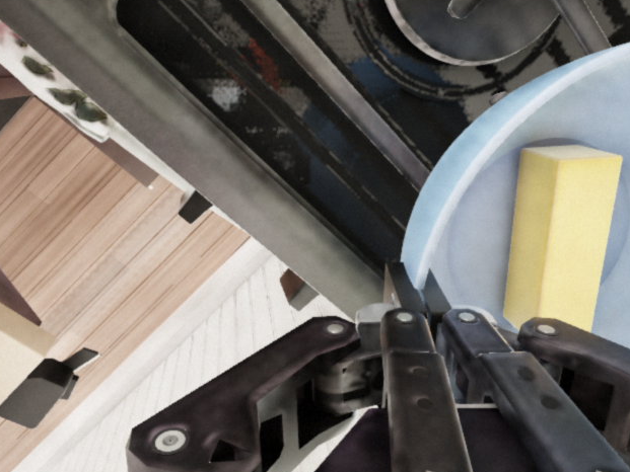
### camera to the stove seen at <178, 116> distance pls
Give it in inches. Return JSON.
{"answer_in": 7.9}

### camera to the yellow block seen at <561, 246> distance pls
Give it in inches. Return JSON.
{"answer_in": 7.4}

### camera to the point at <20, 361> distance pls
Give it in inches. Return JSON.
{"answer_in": 12.6}

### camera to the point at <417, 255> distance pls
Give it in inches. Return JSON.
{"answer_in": 5.8}

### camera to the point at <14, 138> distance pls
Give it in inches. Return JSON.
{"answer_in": 41.5}

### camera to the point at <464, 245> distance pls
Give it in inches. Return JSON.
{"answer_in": 8.4}

